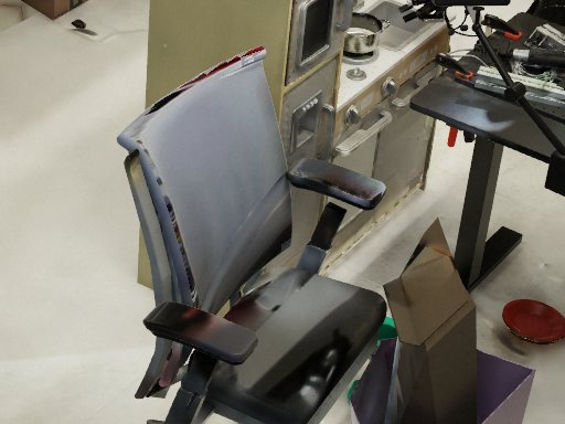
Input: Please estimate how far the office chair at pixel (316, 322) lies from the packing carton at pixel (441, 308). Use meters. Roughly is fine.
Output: about 0.3 m
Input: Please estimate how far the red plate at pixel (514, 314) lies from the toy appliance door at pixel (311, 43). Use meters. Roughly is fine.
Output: about 1.0 m
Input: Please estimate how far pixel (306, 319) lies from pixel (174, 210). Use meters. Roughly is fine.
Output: about 0.5 m
